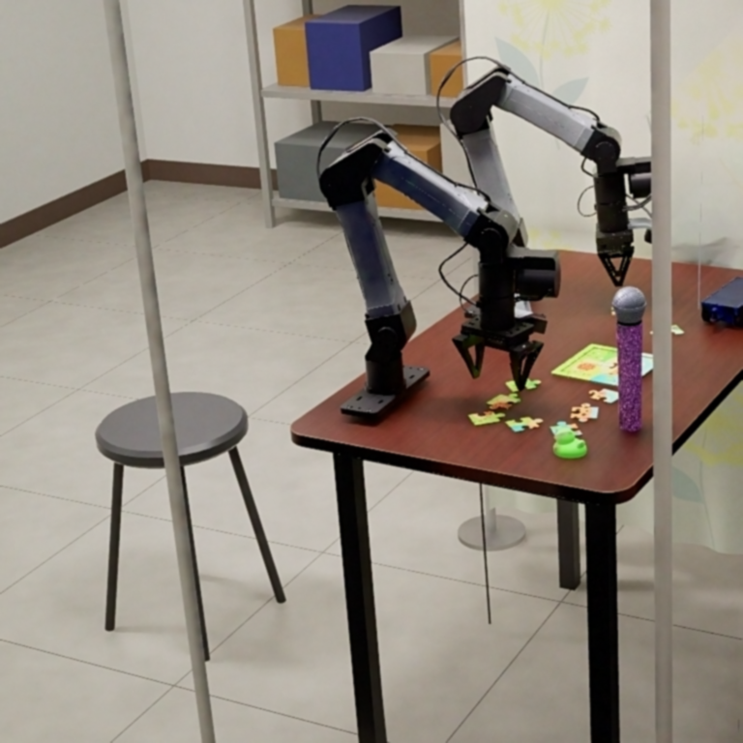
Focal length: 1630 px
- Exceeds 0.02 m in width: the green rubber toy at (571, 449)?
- Yes
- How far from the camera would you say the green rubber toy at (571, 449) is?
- 2.46 m
